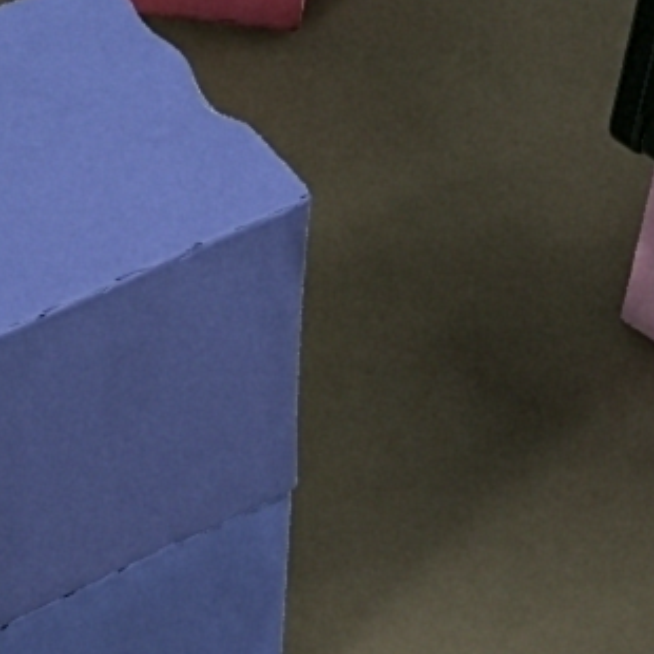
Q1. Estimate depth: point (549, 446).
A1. 519 mm, roughly.

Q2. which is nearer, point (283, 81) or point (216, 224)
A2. Point (216, 224) is closer.

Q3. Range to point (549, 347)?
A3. Its depth is about 537 mm.

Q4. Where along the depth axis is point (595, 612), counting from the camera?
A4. Estimated at 493 mm.

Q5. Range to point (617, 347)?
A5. Maybe 538 mm.

